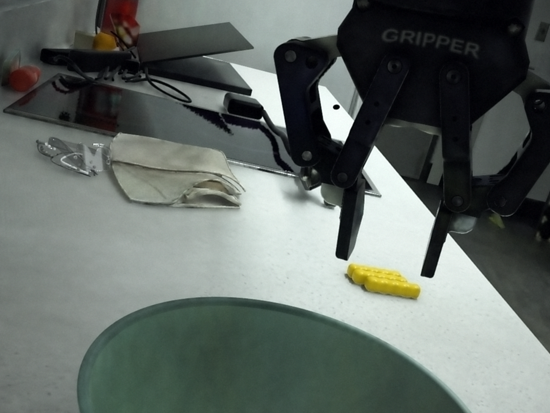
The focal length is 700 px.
* **3D dist the surface at (350, 39) to the beige folded cloth at (194, 179) (metres):** 0.450
* **measured depth of the beige folded cloth at (194, 179) (metres):** 0.741
* **distance from the surface at (365, 33) to the surface at (222, 383) (metres):** 0.181
* **the surface at (245, 83) z-depth (metres):** 1.482
* **the surface at (78, 42) camera distance (metres):** 1.431
* **the surface at (144, 22) depth value (metres):** 1.903
